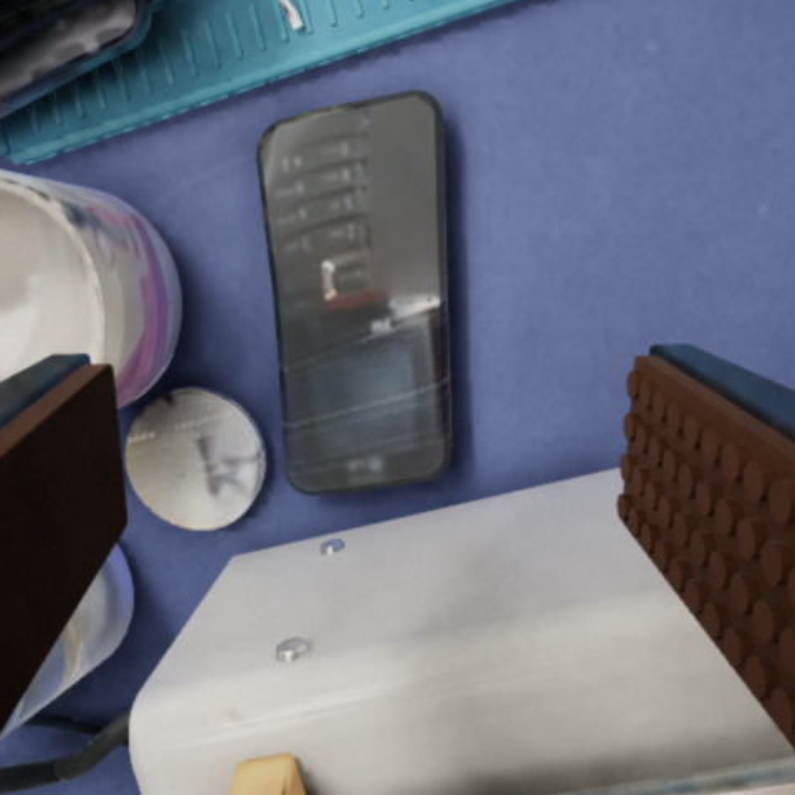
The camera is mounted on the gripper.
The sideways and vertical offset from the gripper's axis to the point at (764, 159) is 10.7 cm to the right and 3.2 cm up.
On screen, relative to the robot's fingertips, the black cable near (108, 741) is lower.
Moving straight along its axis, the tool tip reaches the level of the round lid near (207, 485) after 13.1 cm.
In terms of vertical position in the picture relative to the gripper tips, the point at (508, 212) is further up.
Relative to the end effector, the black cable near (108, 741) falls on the left.
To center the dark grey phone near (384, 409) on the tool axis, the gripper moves 0.8 cm to the right and 3.4 cm down.
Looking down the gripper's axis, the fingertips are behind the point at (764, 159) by 13.3 cm.
